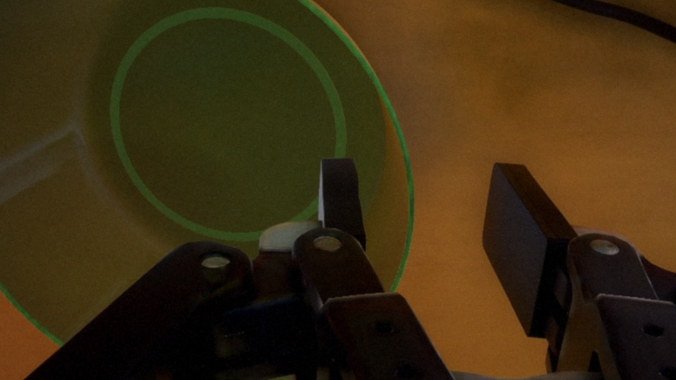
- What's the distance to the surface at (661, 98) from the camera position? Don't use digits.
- one hundred ninety-five millimetres
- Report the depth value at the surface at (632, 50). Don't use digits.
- one hundred ninety-two millimetres
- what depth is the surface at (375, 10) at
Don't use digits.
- two hundred two millimetres
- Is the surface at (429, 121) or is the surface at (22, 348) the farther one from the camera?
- the surface at (22, 348)
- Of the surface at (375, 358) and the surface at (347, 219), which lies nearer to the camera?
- the surface at (375, 358)
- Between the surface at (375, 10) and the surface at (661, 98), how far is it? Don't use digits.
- seventy-eight millimetres
